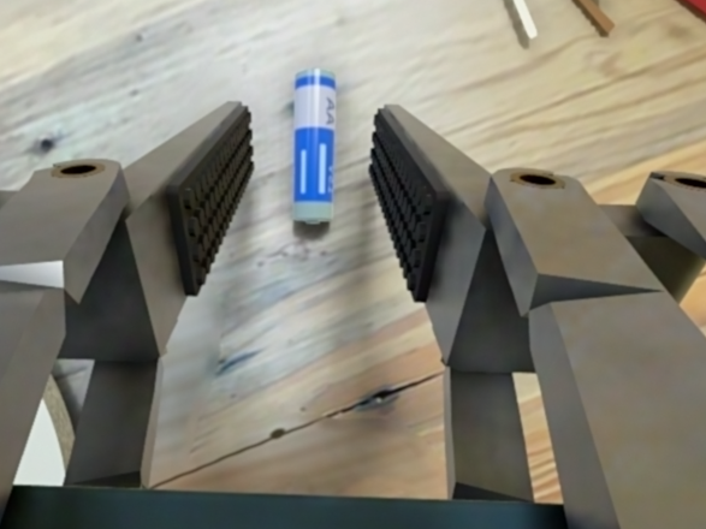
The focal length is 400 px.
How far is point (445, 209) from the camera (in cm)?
6.0
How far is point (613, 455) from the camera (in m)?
0.017
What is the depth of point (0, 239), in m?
0.033
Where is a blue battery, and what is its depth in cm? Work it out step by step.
Position in the image: (308, 178)
Opposite edges: (312, 223), (315, 67)
Apparent size = sqrt((315 - 312)^2 + (223 - 67)^2) = 156 px
Physical size ≈ 4.9 cm
Depth = focal length * physical size / apparent size = 400 * 4.9 / 156 = 12.6 cm
